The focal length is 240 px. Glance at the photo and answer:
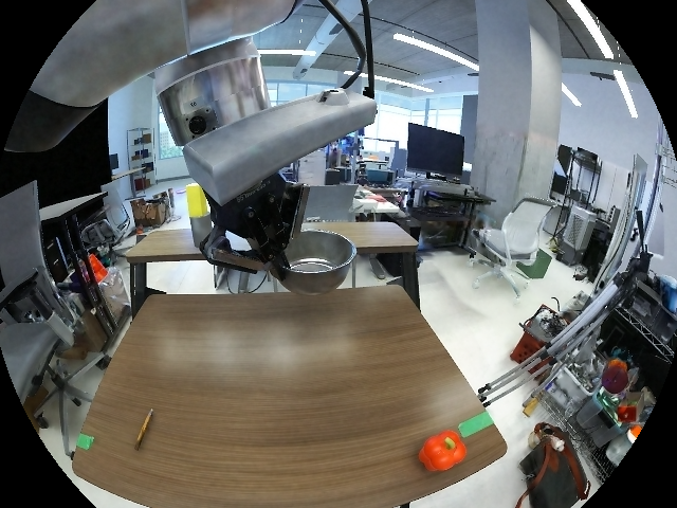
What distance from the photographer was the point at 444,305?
64.38 inches

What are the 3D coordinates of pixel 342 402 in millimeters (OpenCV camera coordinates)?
(5, 211, 298)

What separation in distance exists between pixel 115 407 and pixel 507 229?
7.284ft

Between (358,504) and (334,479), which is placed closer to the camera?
(358,504)

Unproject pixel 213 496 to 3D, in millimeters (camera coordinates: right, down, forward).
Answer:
(-143, 277, 147)

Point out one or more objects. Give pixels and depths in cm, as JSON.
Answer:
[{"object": "red bell pepper", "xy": [437, 458], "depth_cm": 17.7}, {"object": "bag", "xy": [535, 431], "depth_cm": 57.4}, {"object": "office chair", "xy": [88, 363], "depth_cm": 67.2}, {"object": "white chair", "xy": [508, 248], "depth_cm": 157.1}]

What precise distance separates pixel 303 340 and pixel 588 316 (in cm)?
94.6

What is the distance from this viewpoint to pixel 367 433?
0.836 ft

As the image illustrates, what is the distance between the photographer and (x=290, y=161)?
0.124 metres

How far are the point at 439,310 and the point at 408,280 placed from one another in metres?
1.190

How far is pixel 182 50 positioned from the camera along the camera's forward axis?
6.1 centimetres

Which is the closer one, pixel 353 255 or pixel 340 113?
pixel 340 113

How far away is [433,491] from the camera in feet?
0.561

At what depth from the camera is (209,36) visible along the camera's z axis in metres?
0.061

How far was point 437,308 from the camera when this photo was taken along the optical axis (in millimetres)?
1601

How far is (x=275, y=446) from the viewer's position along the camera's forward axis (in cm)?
22.9

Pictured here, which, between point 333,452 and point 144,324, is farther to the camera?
point 144,324

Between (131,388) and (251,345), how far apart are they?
0.769 feet
